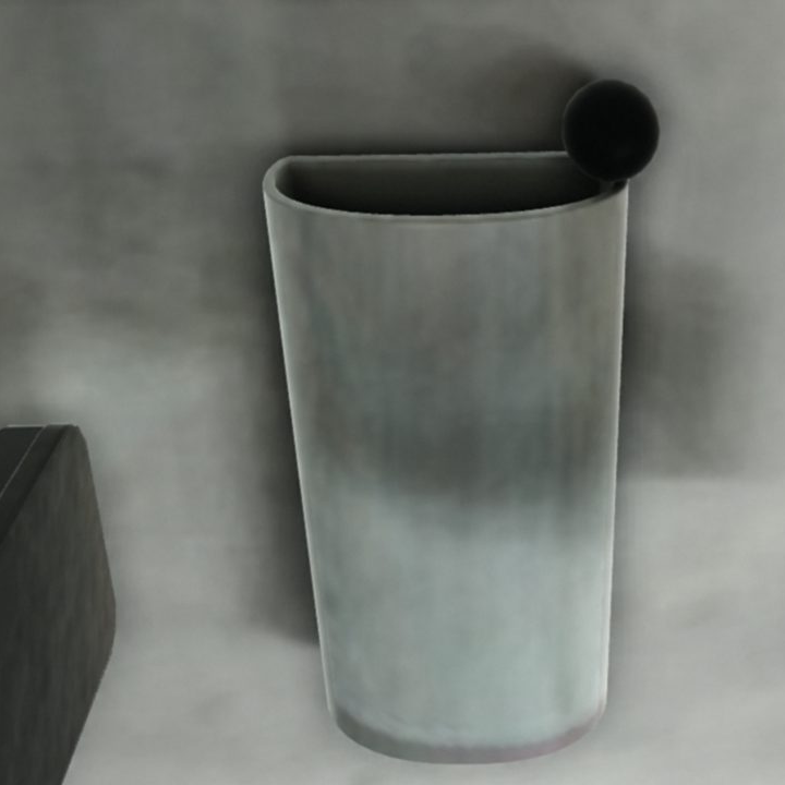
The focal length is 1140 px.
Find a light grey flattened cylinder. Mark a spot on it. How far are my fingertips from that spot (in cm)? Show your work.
Where the fingertips would meet: at (469, 496), depth ~ 9.6 cm
Light grey flattened cylinder: at (434, 442), depth ~ 8.6 cm
Ahead = object depth - fingertip depth = 8.6 - 9.6 = -1.0 cm
Right of the fingertips ~ -0.3 cm
Down from the fingertips ~ -0.5 cm
Total distance = sqrt(ahead**2 + right**2 + down**2) = sqrt((-1.0)**2 + (-0.3)**2 + (-0.5)**2) = 1.2 cm
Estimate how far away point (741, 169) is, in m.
0.09
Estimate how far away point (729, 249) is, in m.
0.10
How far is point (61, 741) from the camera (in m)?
0.08
